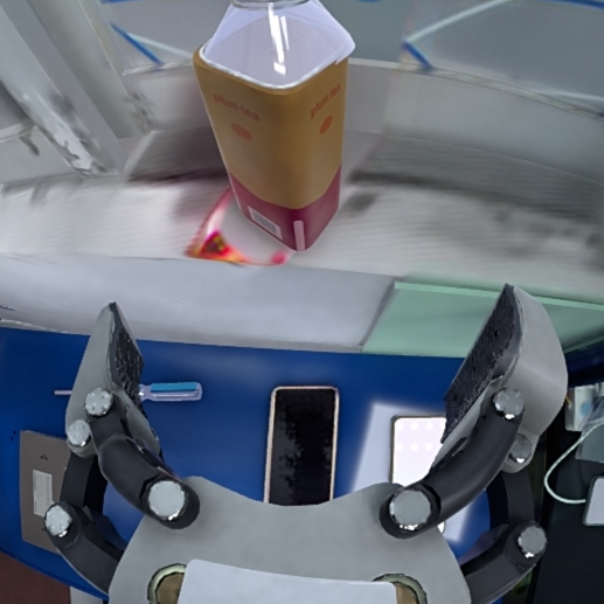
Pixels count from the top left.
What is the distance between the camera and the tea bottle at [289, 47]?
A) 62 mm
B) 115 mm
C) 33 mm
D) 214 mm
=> B) 115 mm
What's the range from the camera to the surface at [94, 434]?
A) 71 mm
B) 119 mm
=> A) 71 mm
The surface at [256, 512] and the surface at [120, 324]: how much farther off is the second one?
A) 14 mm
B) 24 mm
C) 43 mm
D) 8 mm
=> C) 43 mm
